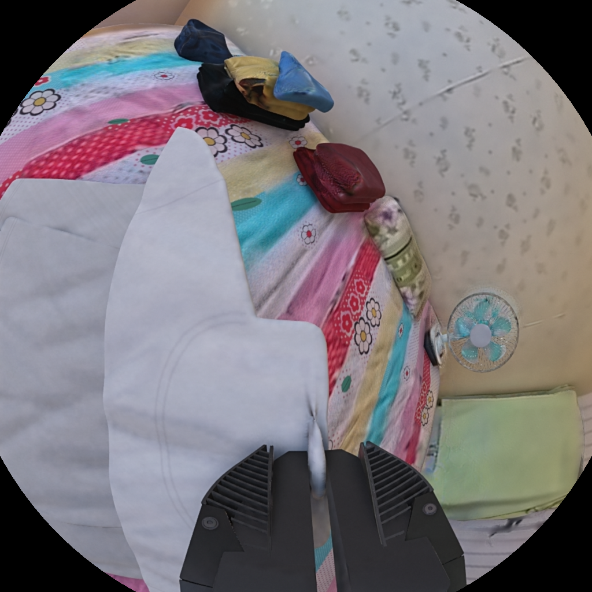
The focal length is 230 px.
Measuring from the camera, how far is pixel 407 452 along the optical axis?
0.622 metres

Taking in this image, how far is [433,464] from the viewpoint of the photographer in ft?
3.787

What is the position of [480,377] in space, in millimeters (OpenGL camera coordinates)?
(1346, -598, -1245)

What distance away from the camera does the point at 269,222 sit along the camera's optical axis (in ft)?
1.498

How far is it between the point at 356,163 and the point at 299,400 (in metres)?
0.625

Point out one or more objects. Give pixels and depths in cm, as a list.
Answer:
- folded navy garment (206, 51): 38.5 cm
- folded blue garment (285, 89): 35.7 cm
- green floral pillow (393, 229): 76.3 cm
- folded dark red garment (361, 182): 51.2 cm

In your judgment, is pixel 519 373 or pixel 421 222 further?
pixel 519 373

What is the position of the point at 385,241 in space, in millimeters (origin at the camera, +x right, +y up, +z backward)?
(311, 190, -751)

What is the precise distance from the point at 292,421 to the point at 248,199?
42.2 centimetres

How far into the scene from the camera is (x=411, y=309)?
839mm

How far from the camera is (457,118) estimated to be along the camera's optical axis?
49.2cm

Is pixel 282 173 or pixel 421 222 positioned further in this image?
pixel 421 222

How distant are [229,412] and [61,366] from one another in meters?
0.237

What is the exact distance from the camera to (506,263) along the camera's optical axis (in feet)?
2.391

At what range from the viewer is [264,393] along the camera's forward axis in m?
0.106

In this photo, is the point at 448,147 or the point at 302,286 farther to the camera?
the point at 448,147

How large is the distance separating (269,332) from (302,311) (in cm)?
35.1

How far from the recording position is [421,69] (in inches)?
16.73
